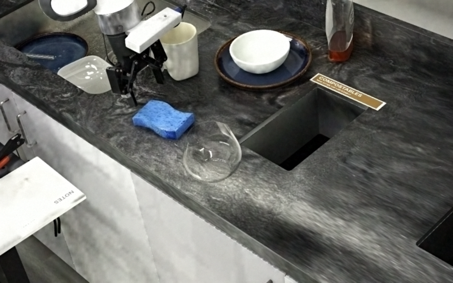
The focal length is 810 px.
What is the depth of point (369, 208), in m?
1.521
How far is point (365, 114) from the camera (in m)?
1.728
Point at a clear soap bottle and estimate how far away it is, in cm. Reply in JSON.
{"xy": [338, 39], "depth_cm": 182.7}
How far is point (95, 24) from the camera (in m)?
2.408
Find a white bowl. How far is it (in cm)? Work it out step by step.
Pixel: (246, 47)
Endpoints: (230, 54), (289, 49)
Span in pixels = √((289 - 230)² + (54 - 49)²) = 59 px
Actual span ≈ 13.4 cm
Depth = focal length · actual span / span in pixels = 810 · 13.4 / 59 = 184.0 cm
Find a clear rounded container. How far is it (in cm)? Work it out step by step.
Pixel: (202, 152)
Endpoints: (205, 181), (220, 122)
Span in pixels = √((220 - 205)² + (181 - 122)²) = 61 px
Actual span ≈ 12.4 cm
Depth = focal length · actual span / span in pixels = 810 · 12.4 / 61 = 164.7 cm
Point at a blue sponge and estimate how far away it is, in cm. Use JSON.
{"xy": [155, 110], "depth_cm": 178.1}
